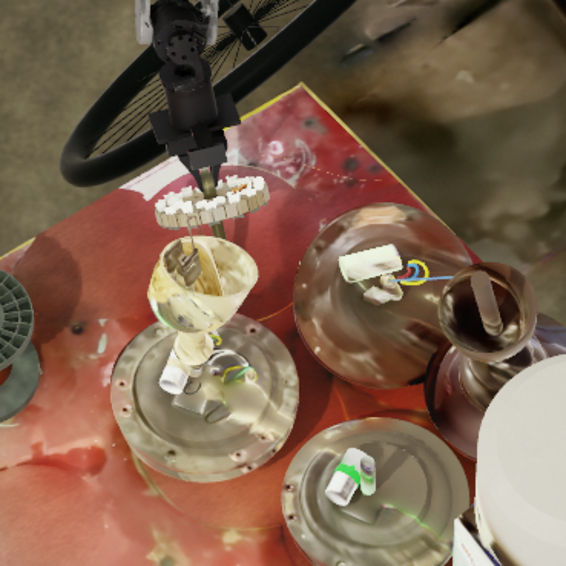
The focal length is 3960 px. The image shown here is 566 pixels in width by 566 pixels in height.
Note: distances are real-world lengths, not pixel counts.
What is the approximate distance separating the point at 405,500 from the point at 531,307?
0.292 m

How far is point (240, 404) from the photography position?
4.618 m

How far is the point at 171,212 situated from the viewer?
4.729m

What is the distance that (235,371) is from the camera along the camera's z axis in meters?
4.639

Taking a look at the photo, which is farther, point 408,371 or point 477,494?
point 408,371

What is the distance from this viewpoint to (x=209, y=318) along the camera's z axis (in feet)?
14.535

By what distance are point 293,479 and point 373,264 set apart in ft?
0.880

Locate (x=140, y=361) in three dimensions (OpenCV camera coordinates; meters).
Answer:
(-0.168, 0.092, 4.670)

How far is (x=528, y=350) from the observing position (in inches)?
179.03

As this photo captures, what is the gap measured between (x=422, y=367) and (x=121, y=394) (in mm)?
359

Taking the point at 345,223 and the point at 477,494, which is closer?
the point at 477,494

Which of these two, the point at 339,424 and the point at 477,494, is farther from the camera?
the point at 339,424

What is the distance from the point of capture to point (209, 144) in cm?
463.4

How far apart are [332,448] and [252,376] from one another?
12.7 cm

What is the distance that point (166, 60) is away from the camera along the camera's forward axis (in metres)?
4.634

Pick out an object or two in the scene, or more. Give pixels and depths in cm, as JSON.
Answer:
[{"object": "grey round metal rotor", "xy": [227, 200], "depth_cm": 473.7}, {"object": "grey fan motor", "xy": [356, 474], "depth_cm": 454.8}]

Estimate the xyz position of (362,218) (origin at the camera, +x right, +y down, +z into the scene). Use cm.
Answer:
(9.5, -7.7, 471.4)

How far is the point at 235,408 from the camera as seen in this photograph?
461.5cm
